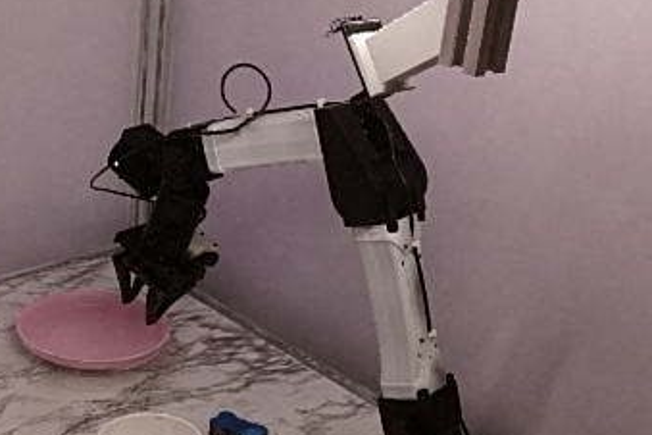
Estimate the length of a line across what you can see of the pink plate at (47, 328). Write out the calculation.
True size ≈ 19.8 cm
Edge pixels: (15, 331), (170, 331)
Size in the image = 170 - 15 = 155 px
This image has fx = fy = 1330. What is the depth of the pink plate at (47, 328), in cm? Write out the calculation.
Distance = focal length · true size / size in the image = 1330 · 19.8 / 155 = 169.9 cm
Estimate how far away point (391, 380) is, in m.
1.437
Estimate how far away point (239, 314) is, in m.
1.989
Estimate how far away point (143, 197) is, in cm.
158.3
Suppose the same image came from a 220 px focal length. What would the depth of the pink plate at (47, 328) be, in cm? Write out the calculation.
Distance = focal length · true size / size in the image = 220 · 19.8 / 155 = 28.1 cm
